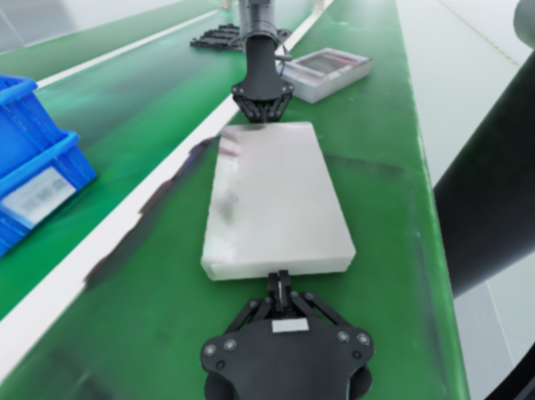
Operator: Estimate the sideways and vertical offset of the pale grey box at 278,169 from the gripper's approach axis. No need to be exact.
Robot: 1 cm right, 7 cm up
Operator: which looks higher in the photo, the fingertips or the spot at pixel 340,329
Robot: the fingertips
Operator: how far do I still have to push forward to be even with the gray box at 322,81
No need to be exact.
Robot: about 28 cm
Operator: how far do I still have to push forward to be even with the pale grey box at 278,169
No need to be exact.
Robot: about 7 cm
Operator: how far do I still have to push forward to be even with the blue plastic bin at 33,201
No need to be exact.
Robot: about 7 cm
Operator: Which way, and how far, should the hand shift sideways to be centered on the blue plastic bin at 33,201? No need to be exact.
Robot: 24 cm left
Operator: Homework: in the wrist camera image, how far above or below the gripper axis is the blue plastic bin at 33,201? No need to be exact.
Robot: 4 cm up
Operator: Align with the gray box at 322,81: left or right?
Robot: right
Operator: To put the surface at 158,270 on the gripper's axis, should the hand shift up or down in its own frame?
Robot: down
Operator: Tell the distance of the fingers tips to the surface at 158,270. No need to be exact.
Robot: about 11 cm
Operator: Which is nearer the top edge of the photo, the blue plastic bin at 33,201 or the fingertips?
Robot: the blue plastic bin at 33,201
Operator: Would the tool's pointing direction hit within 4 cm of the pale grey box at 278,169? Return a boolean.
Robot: false
